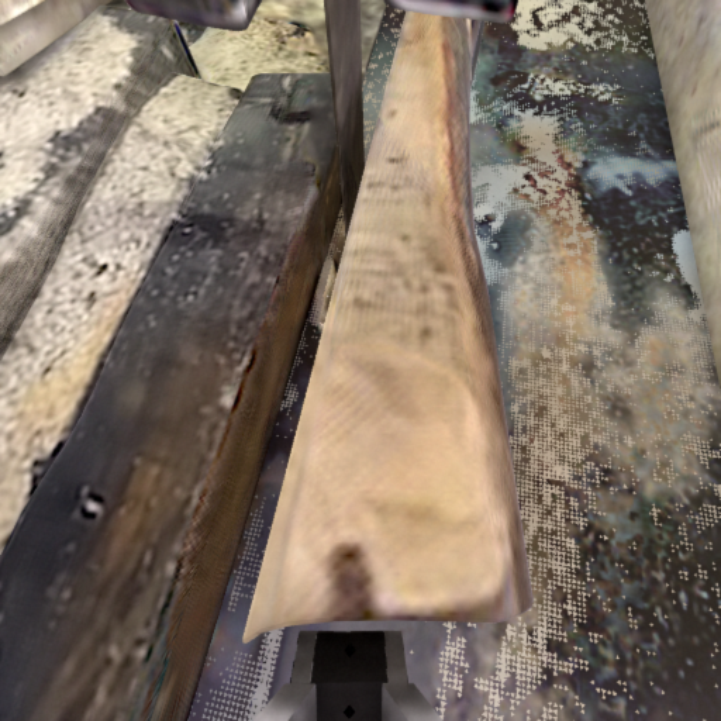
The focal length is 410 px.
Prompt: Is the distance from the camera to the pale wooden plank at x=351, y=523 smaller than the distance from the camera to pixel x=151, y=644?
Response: yes

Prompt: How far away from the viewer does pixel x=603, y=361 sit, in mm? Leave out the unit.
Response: 237

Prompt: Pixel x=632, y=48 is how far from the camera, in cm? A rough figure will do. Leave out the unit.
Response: 37

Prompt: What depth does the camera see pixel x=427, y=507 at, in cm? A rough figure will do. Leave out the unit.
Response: 10

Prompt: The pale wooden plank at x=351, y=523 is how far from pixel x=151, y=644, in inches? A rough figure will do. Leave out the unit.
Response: 4

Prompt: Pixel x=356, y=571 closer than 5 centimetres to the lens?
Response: no

